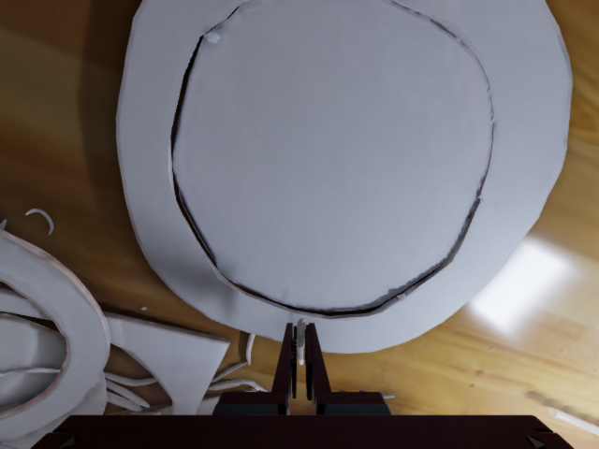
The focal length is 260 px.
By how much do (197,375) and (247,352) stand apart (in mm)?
54

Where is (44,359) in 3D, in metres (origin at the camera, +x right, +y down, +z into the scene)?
(-0.215, 0.114, 0.216)

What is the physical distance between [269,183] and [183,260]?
3.22 inches

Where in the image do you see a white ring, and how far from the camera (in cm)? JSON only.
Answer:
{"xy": [36, 266], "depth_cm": 16.5}

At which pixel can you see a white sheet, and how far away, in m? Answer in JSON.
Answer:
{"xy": [171, 353], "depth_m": 0.219}

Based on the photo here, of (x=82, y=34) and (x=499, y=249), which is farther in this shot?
(x=499, y=249)

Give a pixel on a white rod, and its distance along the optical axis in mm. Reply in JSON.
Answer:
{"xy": [589, 427], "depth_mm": 252}

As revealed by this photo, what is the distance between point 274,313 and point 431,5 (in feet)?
0.692

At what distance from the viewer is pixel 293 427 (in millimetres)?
82

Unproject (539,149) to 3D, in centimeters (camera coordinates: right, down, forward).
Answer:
(14.5, -4.5, 15.4)

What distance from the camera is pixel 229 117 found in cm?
14.6

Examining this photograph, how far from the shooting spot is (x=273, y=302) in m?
0.209

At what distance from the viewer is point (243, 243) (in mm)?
180

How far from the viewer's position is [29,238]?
7.23 inches

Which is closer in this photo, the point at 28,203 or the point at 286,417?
the point at 286,417

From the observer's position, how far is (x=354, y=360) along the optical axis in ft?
0.784

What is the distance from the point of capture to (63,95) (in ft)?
0.478

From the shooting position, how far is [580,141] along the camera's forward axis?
0.158 m

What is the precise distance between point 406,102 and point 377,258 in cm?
10.3

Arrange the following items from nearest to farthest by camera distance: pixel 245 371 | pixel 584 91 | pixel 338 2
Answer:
pixel 338 2 → pixel 584 91 → pixel 245 371
